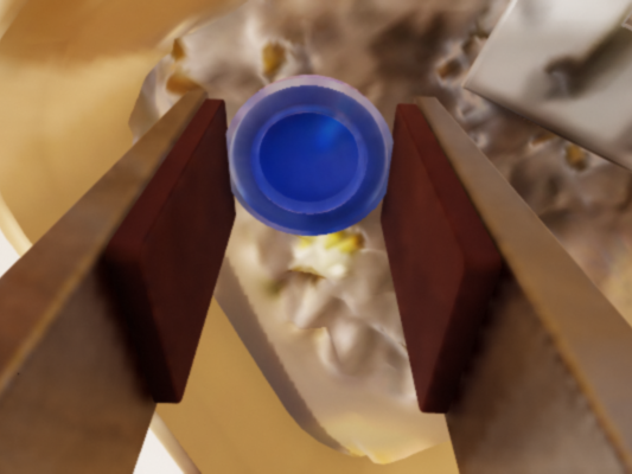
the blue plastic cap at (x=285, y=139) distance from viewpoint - 7.4 cm.
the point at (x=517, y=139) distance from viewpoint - 11.2 cm.
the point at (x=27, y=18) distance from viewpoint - 7.3 cm.
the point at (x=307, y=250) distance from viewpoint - 11.7 cm.
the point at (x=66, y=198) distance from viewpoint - 9.5 cm.
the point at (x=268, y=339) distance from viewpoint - 12.6 cm.
